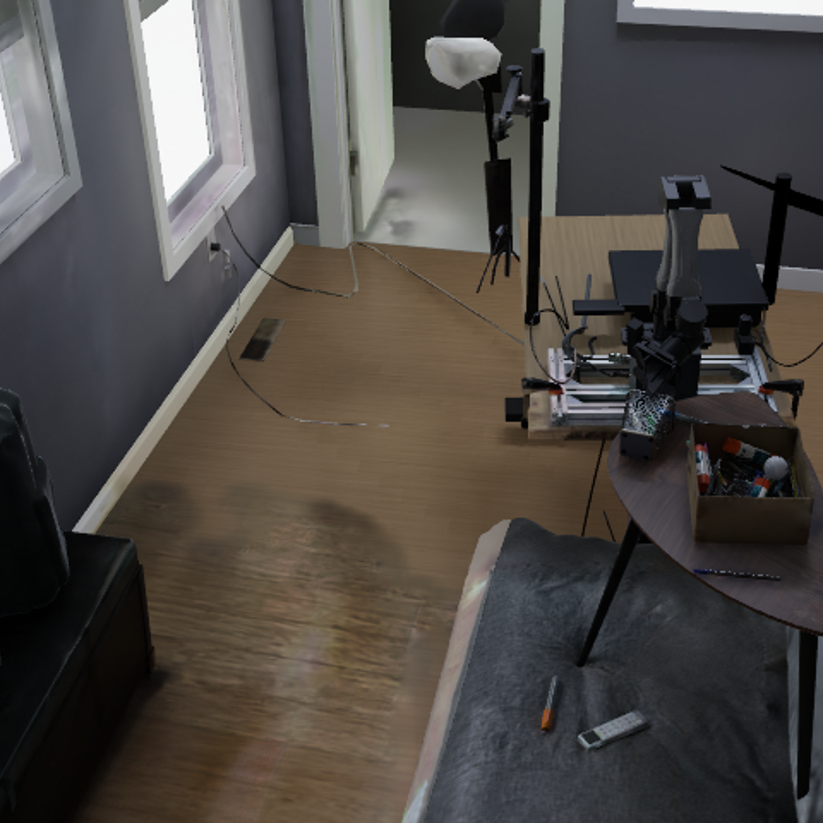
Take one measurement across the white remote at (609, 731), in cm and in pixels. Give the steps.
Actual size: about 14.2 cm
Opposite edges: (581, 743), (644, 717)
Apparent size = sqrt((644 - 581)^2 + (743 - 717)^2) = 68 px
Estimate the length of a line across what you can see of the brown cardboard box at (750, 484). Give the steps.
Actual size: about 21.8 cm
Opposite edges: (687, 484), (810, 484)
Apparent size = 810 - 687 = 123 px
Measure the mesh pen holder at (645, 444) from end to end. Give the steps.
Actual size: about 12.5 cm
Opposite edges: (642, 459), (652, 397)
Apparent size = sqrt((652 - 642)^2 + (459 - 397)^2) = 63 px
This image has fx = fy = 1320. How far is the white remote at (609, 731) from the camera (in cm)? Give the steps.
Distance from the camera = focal length * actual size / apparent size = 1320 * 14.2 / 68 = 275.6 cm
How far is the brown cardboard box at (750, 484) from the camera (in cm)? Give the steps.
Distance from the camera = focal length * actual size / apparent size = 1320 * 21.8 / 123 = 234.0 cm
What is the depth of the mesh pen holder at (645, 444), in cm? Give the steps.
Distance from the camera = focal length * actual size / apparent size = 1320 * 12.5 / 63 = 261.9 cm
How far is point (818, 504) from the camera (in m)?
2.456
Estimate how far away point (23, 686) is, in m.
2.854
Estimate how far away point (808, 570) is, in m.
2.302
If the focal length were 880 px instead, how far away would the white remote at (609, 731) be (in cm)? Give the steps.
Distance from the camera = focal length * actual size / apparent size = 880 * 14.2 / 68 = 183.8 cm
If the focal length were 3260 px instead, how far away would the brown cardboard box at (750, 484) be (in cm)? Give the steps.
Distance from the camera = focal length * actual size / apparent size = 3260 * 21.8 / 123 = 577.8 cm
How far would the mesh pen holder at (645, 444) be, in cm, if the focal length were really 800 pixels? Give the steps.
Distance from the camera = focal length * actual size / apparent size = 800 * 12.5 / 63 = 158.7 cm
